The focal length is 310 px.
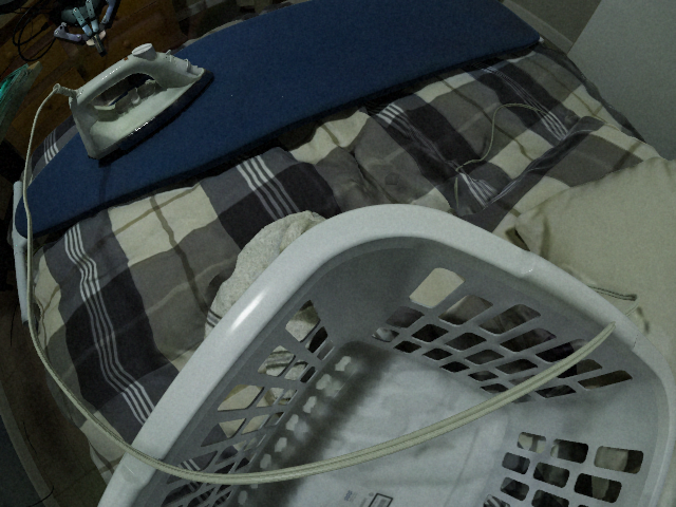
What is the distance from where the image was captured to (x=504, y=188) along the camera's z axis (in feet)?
1.432

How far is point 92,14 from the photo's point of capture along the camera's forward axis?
0.901 feet

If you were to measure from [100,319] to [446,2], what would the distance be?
3.244 feet

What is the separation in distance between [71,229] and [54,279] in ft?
0.295

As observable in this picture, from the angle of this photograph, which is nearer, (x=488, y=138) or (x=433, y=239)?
(x=433, y=239)

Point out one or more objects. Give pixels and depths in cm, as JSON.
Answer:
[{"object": "white laundry basket", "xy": [360, 404], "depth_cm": 36.1}, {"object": "iron power cord", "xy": [296, 471], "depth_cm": 10.8}, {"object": "white iron", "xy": [112, 130], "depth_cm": 37.4}]

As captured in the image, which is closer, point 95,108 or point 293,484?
point 293,484

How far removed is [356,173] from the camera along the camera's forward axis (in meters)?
0.452

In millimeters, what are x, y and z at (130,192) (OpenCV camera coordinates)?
(-318, -93, 400)

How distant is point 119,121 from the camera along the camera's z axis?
1.250 feet

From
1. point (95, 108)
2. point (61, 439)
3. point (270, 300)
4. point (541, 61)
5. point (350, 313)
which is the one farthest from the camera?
point (61, 439)

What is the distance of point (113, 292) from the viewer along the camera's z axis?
1.165ft

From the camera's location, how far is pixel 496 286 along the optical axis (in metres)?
0.185

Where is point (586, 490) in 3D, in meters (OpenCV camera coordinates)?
(0.397, 0.379, 0.280)

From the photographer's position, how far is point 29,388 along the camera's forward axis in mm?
857

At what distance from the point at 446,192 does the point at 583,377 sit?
31.8 centimetres

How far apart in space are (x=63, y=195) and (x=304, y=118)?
0.436 metres

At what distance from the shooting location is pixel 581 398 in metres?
0.233
